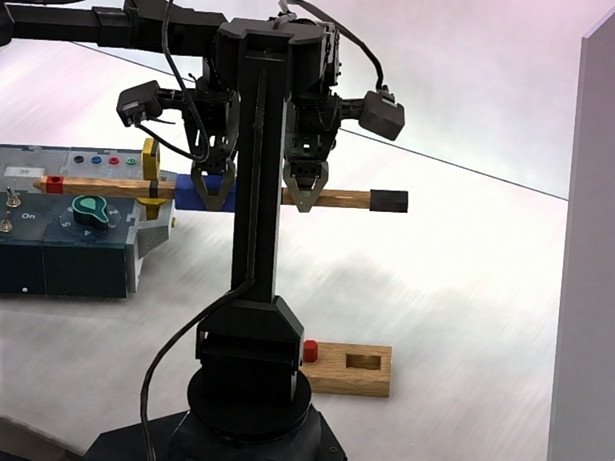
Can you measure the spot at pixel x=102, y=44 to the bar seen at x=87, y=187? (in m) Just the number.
0.25
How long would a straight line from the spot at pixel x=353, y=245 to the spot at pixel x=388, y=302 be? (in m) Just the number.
0.13
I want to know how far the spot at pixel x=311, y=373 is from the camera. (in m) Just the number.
1.87
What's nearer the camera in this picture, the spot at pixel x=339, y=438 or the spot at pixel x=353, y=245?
spot at pixel x=339, y=438
